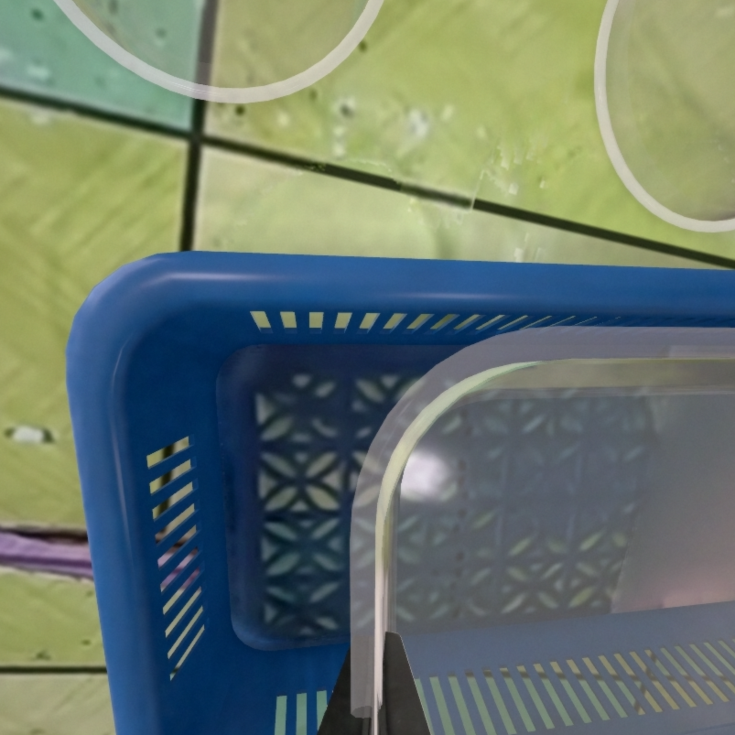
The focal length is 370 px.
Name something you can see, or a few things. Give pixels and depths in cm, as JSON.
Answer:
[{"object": "blue plastic basket", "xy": [147, 393], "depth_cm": 9.0}]

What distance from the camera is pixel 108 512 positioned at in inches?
3.17

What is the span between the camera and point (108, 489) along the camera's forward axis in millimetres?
80

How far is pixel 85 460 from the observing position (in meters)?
0.080

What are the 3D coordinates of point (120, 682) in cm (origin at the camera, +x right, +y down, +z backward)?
(-6.2, 7.9, -8.4)

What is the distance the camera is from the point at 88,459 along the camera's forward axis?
79 mm

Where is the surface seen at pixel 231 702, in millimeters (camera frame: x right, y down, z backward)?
(-47, 115, -115)

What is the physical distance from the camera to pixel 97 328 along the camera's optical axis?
0.078 metres

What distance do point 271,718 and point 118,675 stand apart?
0.060 meters

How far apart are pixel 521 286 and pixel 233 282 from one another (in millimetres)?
66

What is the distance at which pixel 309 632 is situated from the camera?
5.42 inches

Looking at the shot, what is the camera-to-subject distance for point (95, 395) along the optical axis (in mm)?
79

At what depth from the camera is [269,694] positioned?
121mm

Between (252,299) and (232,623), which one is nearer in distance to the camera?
(252,299)

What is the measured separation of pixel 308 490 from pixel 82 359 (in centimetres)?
8.2

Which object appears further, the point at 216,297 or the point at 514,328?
the point at 514,328

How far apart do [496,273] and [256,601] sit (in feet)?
0.461
